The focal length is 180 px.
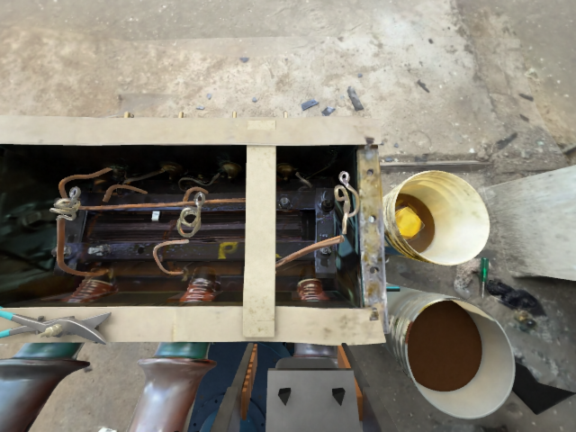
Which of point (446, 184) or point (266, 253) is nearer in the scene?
point (266, 253)

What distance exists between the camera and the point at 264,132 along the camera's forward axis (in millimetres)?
282

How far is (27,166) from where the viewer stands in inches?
13.32

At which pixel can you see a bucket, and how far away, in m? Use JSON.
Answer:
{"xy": [472, 347], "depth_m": 0.577}

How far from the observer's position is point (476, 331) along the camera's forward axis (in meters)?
0.586

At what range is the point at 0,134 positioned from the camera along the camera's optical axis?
0.274 meters

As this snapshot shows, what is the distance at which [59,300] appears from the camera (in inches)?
13.46

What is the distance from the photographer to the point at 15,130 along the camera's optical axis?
0.277m

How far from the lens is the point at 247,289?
0.854 ft

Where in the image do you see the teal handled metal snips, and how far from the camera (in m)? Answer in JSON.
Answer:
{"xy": [55, 325], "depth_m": 0.242}

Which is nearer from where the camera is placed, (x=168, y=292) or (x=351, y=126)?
(x=351, y=126)

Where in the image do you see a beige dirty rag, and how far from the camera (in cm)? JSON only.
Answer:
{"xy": [463, 284], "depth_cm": 87.2}

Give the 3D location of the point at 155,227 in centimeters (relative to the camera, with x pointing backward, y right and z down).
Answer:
(-38.0, -28.2, 2.4)

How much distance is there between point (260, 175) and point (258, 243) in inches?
4.16

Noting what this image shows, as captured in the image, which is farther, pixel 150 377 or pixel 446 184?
pixel 446 184

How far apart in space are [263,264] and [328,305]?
0.450 ft

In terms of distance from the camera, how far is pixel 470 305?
549 millimetres

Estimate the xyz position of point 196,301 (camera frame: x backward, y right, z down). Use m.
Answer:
(-0.333, -0.170, 0.160)

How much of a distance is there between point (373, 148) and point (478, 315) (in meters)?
0.680

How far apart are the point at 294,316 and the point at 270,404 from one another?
0.227 m

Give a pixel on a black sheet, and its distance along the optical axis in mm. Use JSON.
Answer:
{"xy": [533, 397], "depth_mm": 784}
